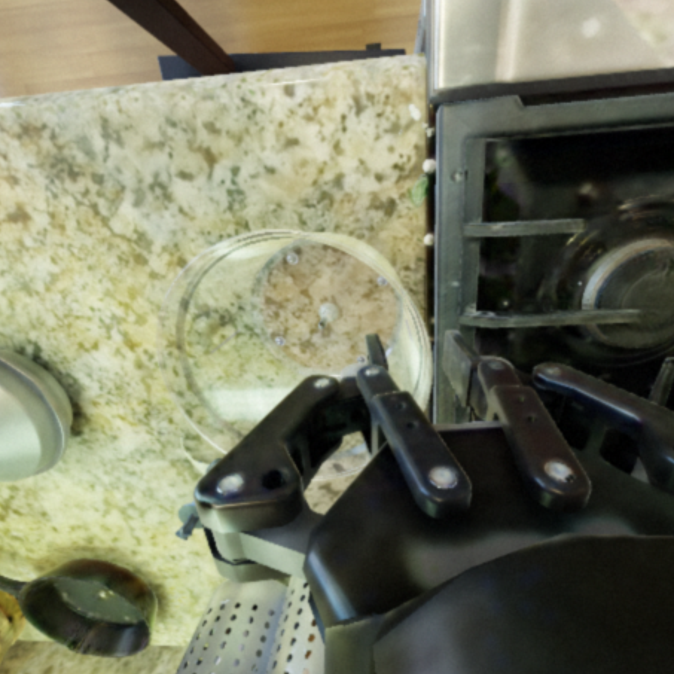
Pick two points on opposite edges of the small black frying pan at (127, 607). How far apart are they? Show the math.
Physical size ~ 16.0 cm
Edge pixels: (19, 607), (157, 607)
Size in the image = 157 - 19 = 138 px
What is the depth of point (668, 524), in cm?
6.6
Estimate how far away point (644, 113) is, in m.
0.179
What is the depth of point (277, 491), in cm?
7.3
